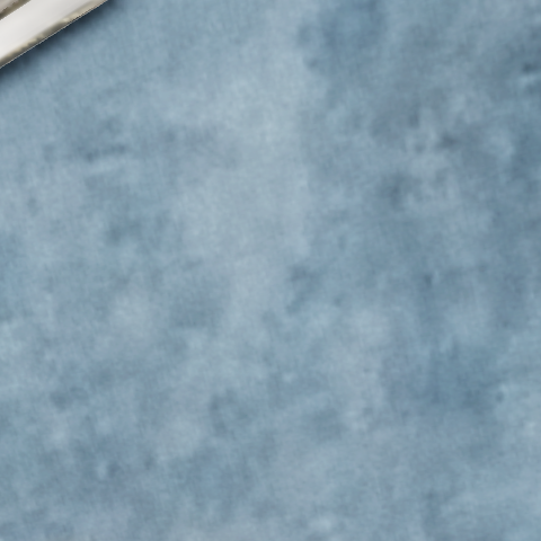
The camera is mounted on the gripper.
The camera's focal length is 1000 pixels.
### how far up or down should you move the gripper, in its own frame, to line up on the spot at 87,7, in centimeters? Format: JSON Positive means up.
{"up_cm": 6.7}

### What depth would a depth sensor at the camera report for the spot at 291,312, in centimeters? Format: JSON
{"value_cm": 24.4}

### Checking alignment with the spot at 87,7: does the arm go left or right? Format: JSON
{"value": "left"}

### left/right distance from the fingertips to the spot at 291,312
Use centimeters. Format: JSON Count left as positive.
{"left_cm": -0.7}

